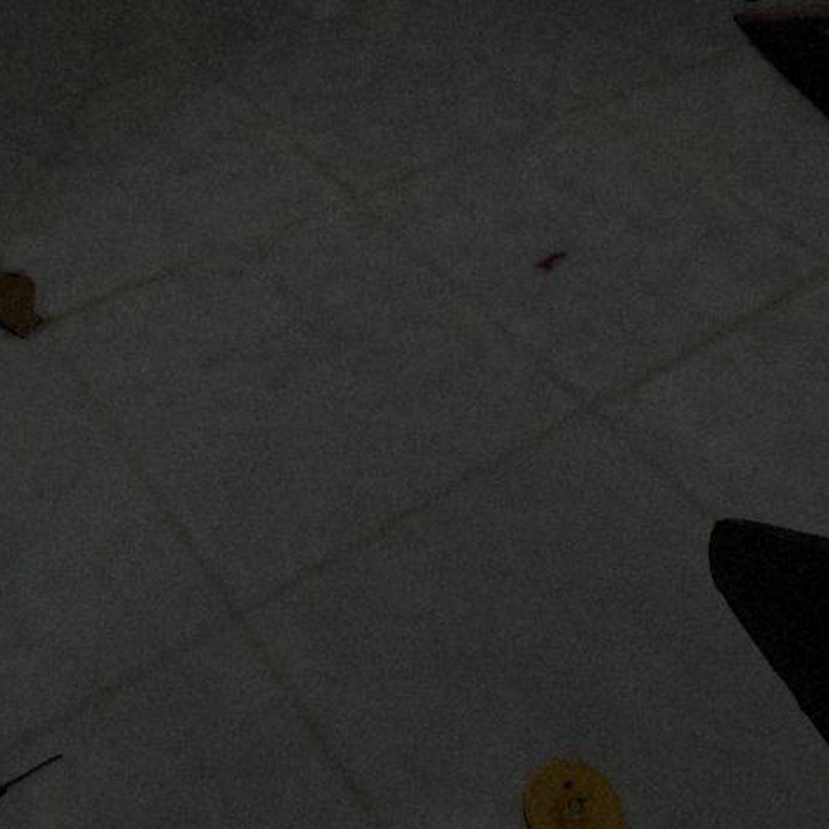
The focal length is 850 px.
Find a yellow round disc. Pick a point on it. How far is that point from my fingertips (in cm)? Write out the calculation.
Where the fingertips would meet: at (277, 510), depth ≈ 10.8 cm
Yellow round disc: at (583, 810), depth ≈ 57.5 cm
Ahead = object depth − fingertip depth = 57.5 − 10.8 = 46.7 cm
Right of the fingertips ≈ 17.6 cm
Down from the fingertips ≈ 25.0 cm
Straight-line distance = √(ahead² + right² + down²) = √(46.7² + 17.6² + 25.0²) = 55.8 cm
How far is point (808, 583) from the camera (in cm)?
7.7
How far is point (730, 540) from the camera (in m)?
0.092
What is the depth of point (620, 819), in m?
0.573
